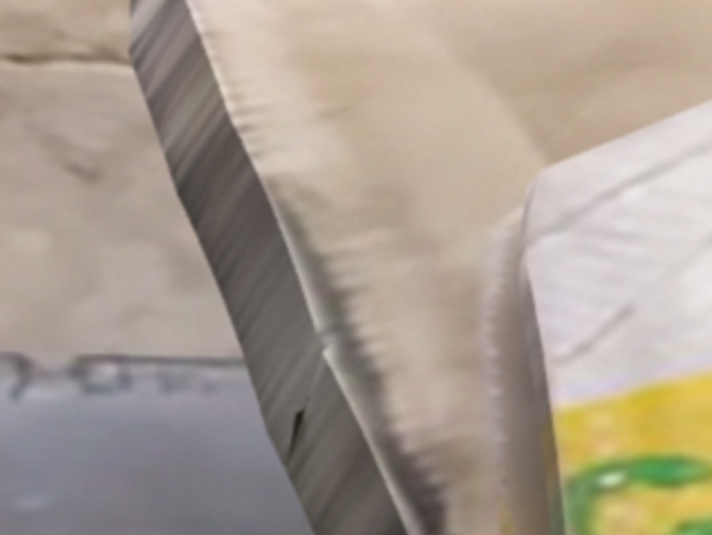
Could you estimate how far pixel <419, 153> is from the camera? Round it.
=> 26 inches
Could you estimate how far pixel <77, 451> is from the camera? Round it.
=> 43 inches
Could you estimate how far pixel <14, 533> is from the camera? Round it.
=> 42 inches
Could you estimate how far pixel <14, 504> is from the camera? Round it.
=> 42 inches
Could you estimate how far pixel <527, 359> is from the camera? Round it.
=> 25 inches
Could you estimate how far pixel <303, 428> is from the camera? Round it.
=> 25 inches
Compute the depth of pixel <173, 495> in camera coordinates. Round it.
=> 43 inches
